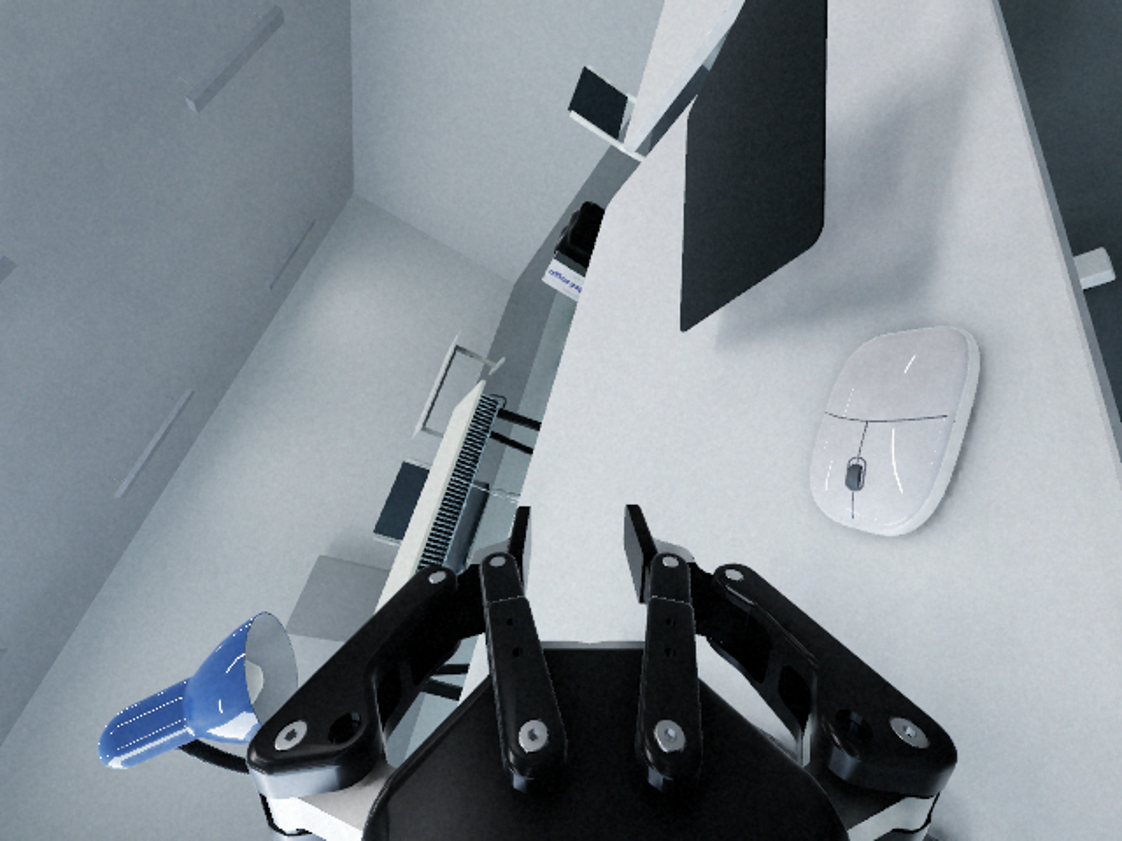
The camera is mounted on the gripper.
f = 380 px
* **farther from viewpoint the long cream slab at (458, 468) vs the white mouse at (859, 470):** The long cream slab.
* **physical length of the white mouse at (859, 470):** 0.110 m.
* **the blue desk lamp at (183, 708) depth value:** 0.334 m.
